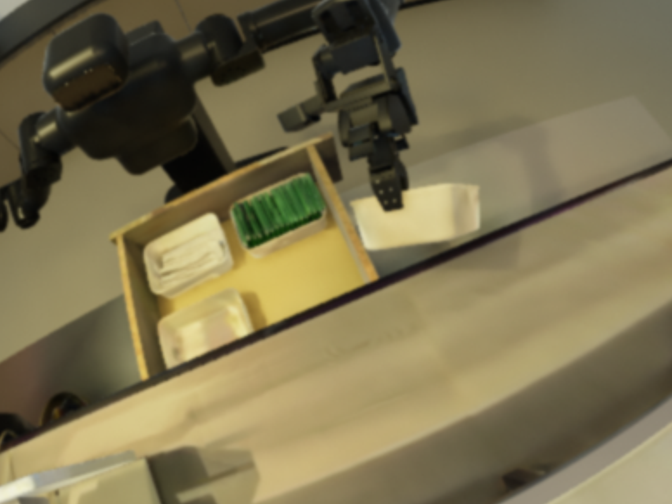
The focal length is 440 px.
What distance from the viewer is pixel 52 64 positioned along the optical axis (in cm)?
58.1

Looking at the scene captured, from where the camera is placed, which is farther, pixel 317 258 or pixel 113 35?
pixel 317 258

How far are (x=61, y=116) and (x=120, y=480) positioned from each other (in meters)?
0.725

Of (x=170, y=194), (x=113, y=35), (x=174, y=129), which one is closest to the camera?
(x=113, y=35)

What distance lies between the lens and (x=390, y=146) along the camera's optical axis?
0.551 meters

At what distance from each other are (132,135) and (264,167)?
13.11 inches

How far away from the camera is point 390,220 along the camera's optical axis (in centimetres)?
58.9

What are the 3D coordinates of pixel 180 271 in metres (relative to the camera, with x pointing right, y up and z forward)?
(-0.401, -0.043, 1.085)

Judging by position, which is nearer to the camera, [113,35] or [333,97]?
[333,97]

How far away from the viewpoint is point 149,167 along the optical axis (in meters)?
0.950

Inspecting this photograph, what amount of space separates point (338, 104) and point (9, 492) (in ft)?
2.137

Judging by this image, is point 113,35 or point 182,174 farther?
point 182,174

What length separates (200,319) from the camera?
3.401ft

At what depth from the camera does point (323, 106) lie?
567 mm

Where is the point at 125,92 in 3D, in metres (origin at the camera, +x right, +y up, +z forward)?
(-0.404, 0.315, 0.745)

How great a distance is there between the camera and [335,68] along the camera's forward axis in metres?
0.553

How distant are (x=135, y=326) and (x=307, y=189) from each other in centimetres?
51.7

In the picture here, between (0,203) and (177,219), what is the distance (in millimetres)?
511

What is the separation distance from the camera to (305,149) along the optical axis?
3.460ft

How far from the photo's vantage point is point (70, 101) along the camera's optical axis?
2.066 feet

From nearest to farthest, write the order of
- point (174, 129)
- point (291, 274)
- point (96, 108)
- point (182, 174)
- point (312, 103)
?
point (312, 103) < point (96, 108) < point (174, 129) < point (291, 274) < point (182, 174)

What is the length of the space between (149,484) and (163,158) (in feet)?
2.286

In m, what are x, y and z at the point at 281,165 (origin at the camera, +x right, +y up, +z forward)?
(-0.135, 0.216, 1.069)
